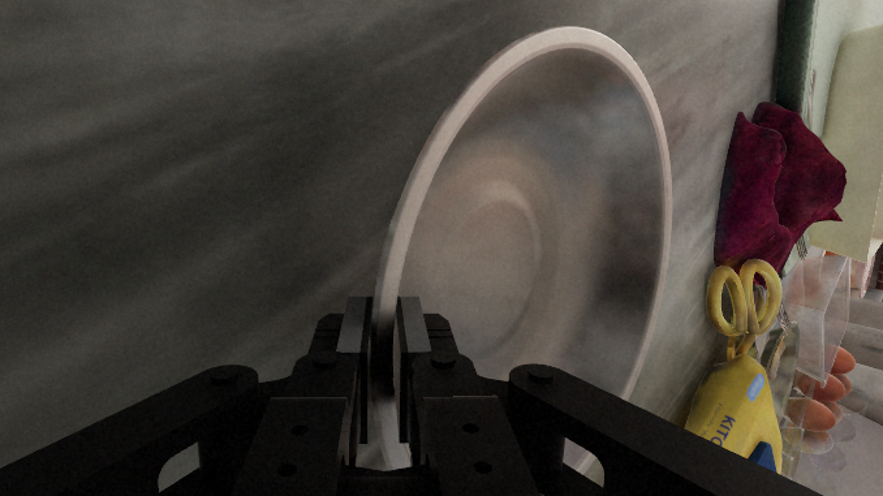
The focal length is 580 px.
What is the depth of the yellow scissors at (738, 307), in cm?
52.8
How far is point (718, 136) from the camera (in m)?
0.447
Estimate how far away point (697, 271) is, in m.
0.467
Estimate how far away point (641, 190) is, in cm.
23.9
